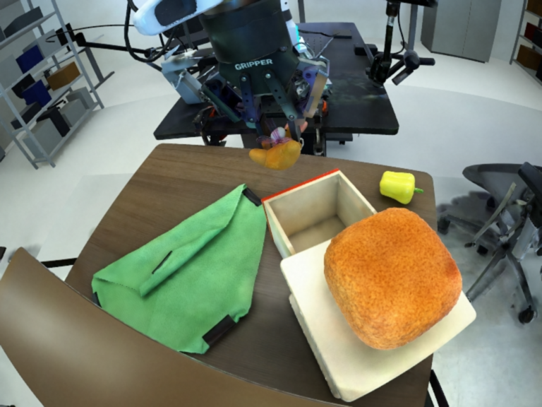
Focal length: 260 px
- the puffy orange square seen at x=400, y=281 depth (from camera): 159 millimetres
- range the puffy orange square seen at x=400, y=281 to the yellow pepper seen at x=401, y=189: 260 millimetres
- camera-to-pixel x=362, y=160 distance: 1471 millimetres
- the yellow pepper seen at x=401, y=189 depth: 379 millimetres
